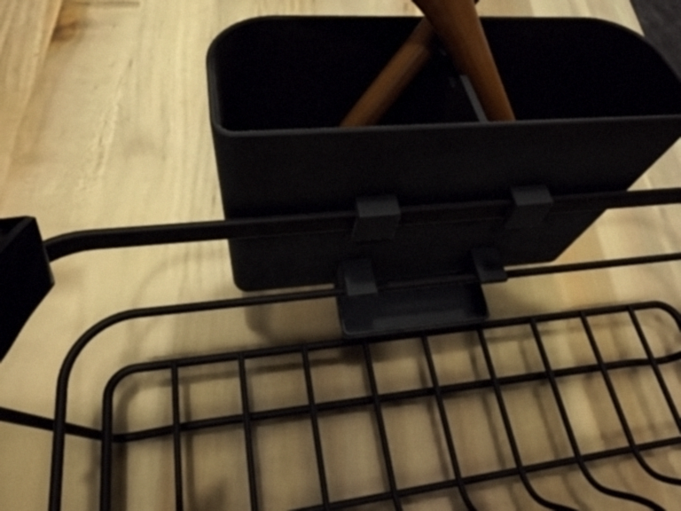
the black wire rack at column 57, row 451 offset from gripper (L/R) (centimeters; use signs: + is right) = -9.3
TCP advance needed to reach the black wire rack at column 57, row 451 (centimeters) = 5.3
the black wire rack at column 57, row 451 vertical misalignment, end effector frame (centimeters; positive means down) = +8.9
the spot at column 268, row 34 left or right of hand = left
